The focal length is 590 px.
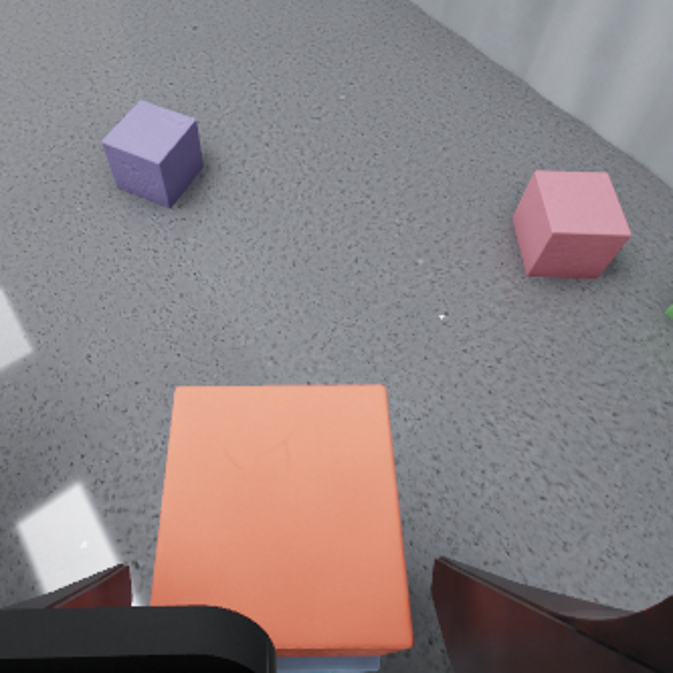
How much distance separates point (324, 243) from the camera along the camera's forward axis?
44.3 centimetres

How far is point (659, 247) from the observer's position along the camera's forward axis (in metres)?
0.463

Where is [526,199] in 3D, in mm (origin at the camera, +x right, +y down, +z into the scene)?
(138, -107, 435)

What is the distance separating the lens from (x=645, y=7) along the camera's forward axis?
1.364 feet

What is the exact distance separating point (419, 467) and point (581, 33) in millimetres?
371

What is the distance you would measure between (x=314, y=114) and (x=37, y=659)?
518 millimetres

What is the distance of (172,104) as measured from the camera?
19.65 inches

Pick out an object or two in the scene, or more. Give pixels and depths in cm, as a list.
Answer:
- red block (562, 215): 40.0 cm
- orange block (328, 579): 14.0 cm
- purple block (152, 170): 41.0 cm

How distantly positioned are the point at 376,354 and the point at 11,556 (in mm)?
240

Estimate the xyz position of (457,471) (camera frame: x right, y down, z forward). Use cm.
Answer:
(6.9, 7.2, 37.8)

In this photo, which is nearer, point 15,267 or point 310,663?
point 310,663

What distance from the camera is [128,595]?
15.2cm

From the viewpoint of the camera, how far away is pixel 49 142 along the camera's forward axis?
469mm

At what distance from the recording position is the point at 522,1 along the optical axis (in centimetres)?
48.8

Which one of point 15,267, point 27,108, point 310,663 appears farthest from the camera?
point 27,108

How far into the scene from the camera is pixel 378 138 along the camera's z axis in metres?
0.496

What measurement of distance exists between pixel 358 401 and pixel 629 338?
33.1 cm
